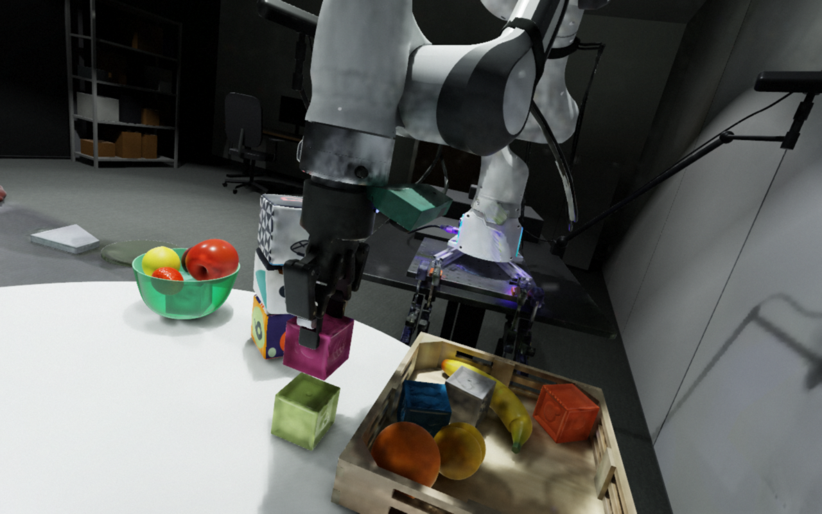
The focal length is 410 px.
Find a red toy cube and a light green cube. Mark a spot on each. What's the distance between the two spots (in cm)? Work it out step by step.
Red toy cube: pixel (577, 416), depth ~ 53.8 cm
Light green cube: pixel (315, 398), depth ~ 46.6 cm
Gap across the image ~ 33.1 cm
Depth gap = 53.8 - 46.6 = 7.2 cm
Straight-line distance = sqrt(gap across the image**2 + depth gap**2) = sqrt(33.1**2 + 7.2**2) = 33.9 cm
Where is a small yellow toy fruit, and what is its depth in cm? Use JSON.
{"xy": [457, 444], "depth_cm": 42.7}
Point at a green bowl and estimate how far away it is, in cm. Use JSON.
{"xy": [173, 305], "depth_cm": 61.6}
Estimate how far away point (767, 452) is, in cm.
105.1
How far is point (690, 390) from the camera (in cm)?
158.6
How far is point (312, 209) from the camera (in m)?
0.390
